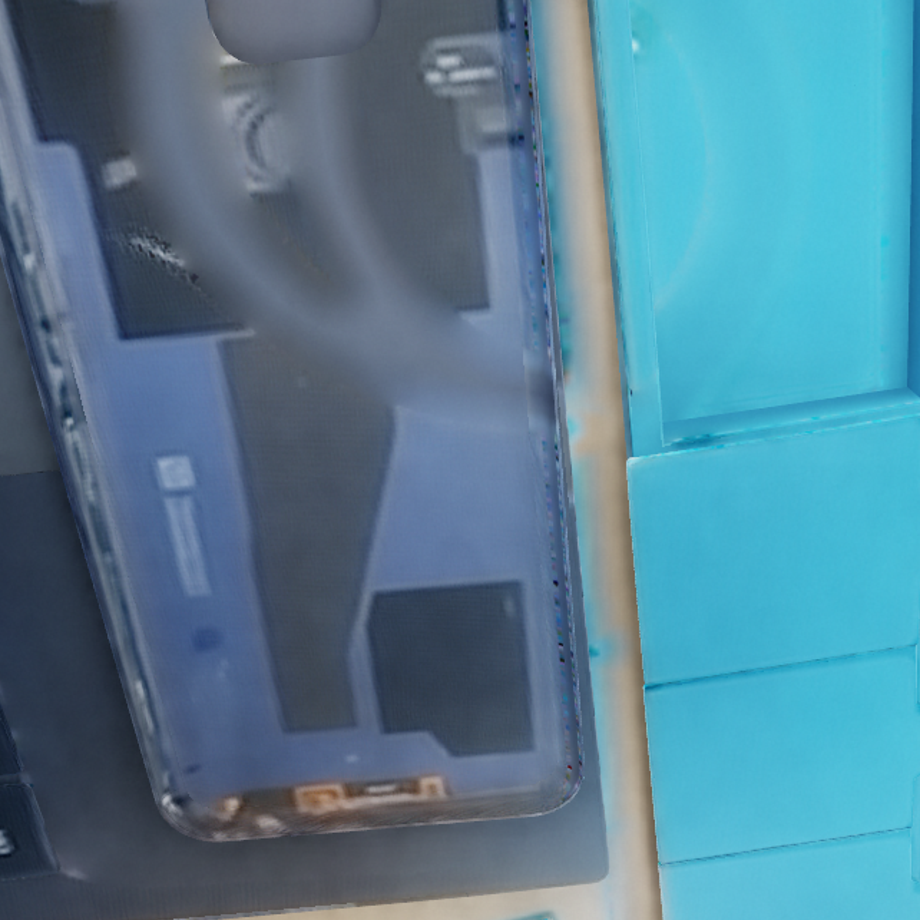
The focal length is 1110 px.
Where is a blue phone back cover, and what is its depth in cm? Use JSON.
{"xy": [387, 384], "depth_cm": 16.8}
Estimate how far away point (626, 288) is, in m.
0.167
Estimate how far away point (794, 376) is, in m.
0.183
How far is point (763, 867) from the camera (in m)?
0.214
